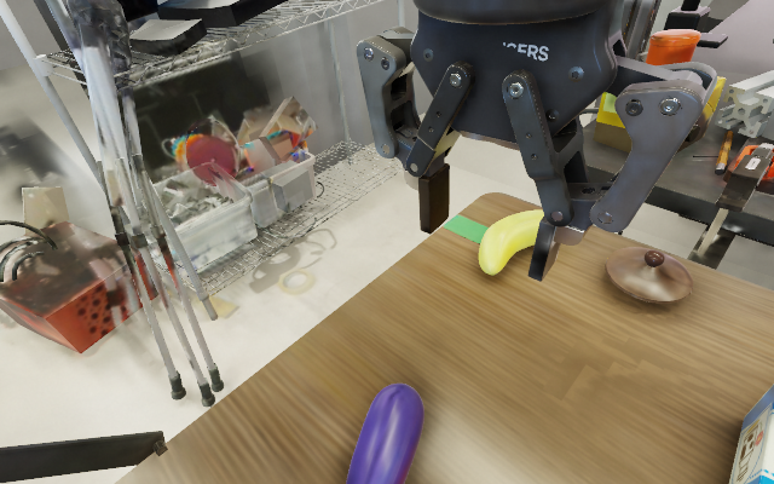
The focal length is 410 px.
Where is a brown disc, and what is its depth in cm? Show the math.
Pixel: (635, 281)
Opposite edges: (643, 299), (655, 250)
Size in pixels = √((655 − 643)² + (299 − 250)²) = 50 px
Actual size ≈ 3.5 cm
Depth = focal length × actual size / size in pixels = 410 × 3.5 / 50 = 28.7 cm
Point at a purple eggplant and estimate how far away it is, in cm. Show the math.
Pixel: (388, 415)
Opposite edges: (361, 429), (417, 447)
Size in pixels = √((417 − 361)² + (447 − 429)²) = 59 px
Actual size ≈ 3.0 cm
Depth = focal length × actual size / size in pixels = 410 × 3.0 / 59 = 20.8 cm
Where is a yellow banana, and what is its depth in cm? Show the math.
Pixel: (525, 223)
Opposite edges: (497, 221), (520, 250)
Size in pixels = √((520 − 497)² + (250 − 221)²) = 37 px
Actual size ≈ 3.0 cm
Depth = focal length × actual size / size in pixels = 410 × 3.0 / 37 = 33.2 cm
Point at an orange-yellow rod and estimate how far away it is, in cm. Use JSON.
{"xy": [726, 142], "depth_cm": 40.0}
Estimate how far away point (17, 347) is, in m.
1.254
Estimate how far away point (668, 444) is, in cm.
22.0
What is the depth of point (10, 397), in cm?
111.7
